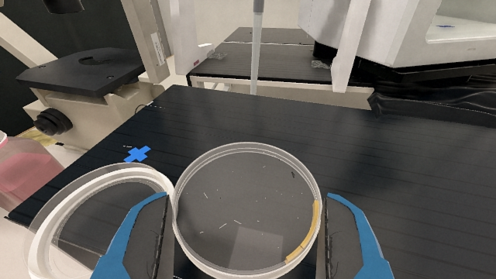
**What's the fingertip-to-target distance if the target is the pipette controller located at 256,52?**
24.6cm.

